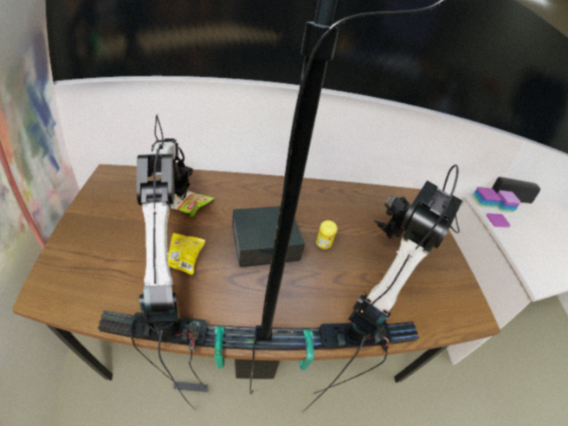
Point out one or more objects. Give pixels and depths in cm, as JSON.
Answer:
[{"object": "yellow cylindrical candy bottle", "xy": [322, 239], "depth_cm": 97.7}, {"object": "thin cable", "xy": [371, 14], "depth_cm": 22.9}, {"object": "yellow snack bag", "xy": [183, 252], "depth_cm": 86.6}]

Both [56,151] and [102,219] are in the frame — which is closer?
[102,219]

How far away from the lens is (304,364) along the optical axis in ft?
2.319

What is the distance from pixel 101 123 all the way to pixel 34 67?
1.424ft

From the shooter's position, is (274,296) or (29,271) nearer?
(274,296)

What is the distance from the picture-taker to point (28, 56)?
74.9 centimetres

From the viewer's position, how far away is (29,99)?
0.832 m

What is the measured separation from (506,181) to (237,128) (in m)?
1.503

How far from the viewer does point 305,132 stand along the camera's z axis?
31.9 cm

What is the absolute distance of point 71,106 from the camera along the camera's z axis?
1074 mm

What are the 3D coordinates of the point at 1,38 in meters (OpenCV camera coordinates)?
(-1.015, -0.597, 0.564)

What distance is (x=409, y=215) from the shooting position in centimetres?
53.8

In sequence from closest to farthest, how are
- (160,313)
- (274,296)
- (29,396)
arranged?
(274,296) < (160,313) < (29,396)

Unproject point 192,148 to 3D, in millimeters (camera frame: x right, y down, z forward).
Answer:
(-416, -290, 1275)

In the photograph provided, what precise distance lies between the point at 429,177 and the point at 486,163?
0.374 m

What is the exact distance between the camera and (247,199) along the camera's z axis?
3.808 ft

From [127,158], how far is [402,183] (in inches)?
54.81

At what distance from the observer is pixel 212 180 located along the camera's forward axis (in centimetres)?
122.5
